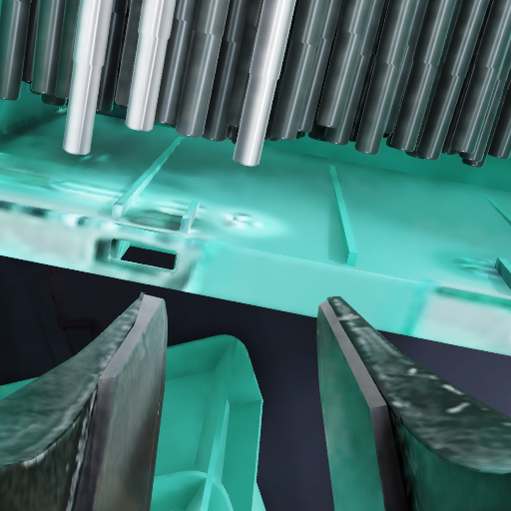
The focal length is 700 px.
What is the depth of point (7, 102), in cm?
27.7
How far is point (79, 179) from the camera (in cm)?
24.7
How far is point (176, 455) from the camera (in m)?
0.31
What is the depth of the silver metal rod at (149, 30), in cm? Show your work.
Real span ≈ 1.0 cm
Endpoints: (137, 29), (170, 34)
Span in the image = √((170 − 137)² + (34 − 29)²) = 33 px
Depth = focal length × real span ÷ span in the image = 700 × 1.0 ÷ 33 = 21.2 cm
